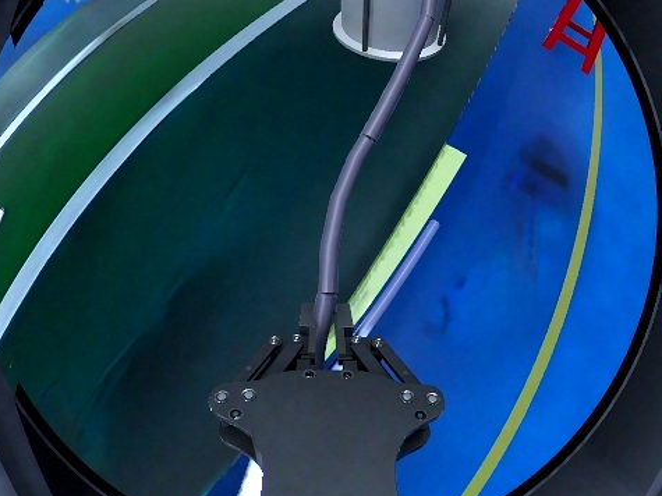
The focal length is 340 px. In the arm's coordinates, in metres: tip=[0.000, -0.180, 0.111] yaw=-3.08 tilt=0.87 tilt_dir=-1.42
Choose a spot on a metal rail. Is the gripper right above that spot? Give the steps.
Metal rail: pixel (108, 170)
Spot straight below the gripper: (329, 338)
Gap right in the image ≈ -0.278 m
Gap up in the image ≈ 0.175 m
Image right, in the arm's axes = (cos(yaw), sin(yaw)) = (cos(-3.08), sin(-3.08)) = (-0.998, -0.062)
Image up, in the arm's axes = (-sin(yaw), cos(yaw)) = (0.062, -0.998)
Move = gap right * image right + gap up * image up = -0.278 * (-0.998, -0.062) + 0.175 * (0.062, -0.998) = (0.288, -0.157) m
Goal = tip + move = (0.000, -0.180) + (0.288, -0.157) = (0.288, -0.337) m
Distance to move = sqrt(0.288^2 + (-0.157)^2) = 0.328 m
Lined up (within 0.02 m)? 0.328 >= 0.02, so no
